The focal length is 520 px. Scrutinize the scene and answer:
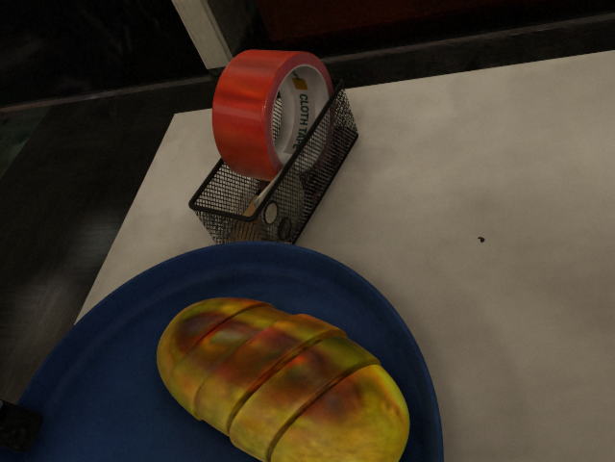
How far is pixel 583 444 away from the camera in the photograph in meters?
0.266

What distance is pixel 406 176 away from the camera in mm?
414

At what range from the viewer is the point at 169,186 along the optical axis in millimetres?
494

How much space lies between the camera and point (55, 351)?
32.6 cm

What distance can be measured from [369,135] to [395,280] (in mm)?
154

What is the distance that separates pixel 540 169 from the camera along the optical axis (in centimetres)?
38.0

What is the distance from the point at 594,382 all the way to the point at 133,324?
0.277m

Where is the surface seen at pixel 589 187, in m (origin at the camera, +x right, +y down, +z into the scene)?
(0.193, -0.030, 0.359)

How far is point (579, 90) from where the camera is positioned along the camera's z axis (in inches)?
16.39

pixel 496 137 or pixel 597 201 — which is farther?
pixel 496 137

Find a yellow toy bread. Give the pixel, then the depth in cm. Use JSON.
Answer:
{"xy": [219, 349], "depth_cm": 27.5}

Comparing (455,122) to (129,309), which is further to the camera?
(455,122)

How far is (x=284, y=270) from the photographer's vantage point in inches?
13.17

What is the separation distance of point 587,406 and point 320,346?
0.479ft

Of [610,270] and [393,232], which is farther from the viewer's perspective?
[393,232]

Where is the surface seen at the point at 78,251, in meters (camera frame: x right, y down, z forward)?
(-0.931, 0.084, 2.124)

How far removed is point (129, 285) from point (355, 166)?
0.204 m

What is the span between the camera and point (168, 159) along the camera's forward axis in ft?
1.712
